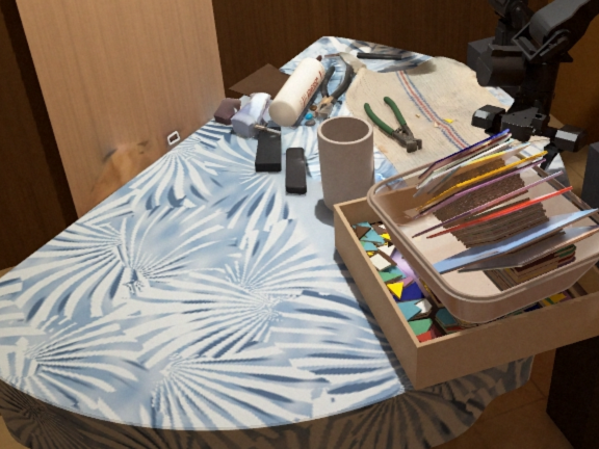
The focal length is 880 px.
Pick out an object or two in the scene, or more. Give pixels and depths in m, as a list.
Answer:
- wooden box [590, 317]: 1.211 m
- white glue bottle [282, 109]: 1.711 m
- coloured tile [515, 151]: 1.310 m
- black handled pliers [326, 101]: 1.769 m

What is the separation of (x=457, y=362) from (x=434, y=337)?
0.047m

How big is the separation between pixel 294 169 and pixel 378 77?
37.4 centimetres

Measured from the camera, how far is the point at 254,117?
1700 mm

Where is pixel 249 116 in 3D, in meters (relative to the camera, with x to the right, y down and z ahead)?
(-0.097, -0.208, 1.699)

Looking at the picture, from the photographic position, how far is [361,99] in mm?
1796

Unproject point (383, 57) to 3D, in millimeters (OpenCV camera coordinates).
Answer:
(183, -365, 1916)

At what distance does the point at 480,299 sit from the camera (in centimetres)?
108.6

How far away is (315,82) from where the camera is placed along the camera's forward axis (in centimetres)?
179.2

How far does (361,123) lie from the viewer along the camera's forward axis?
1.464 meters

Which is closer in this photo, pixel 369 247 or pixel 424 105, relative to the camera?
pixel 369 247

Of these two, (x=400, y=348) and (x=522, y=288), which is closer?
(x=522, y=288)

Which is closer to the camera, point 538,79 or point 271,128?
point 538,79

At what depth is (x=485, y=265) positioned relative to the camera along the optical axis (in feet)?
3.933

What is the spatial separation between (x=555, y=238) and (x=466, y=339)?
19.3cm

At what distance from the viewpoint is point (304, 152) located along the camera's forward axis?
164.3cm

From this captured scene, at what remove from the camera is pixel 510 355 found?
47.51 inches

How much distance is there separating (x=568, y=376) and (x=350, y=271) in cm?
81.3
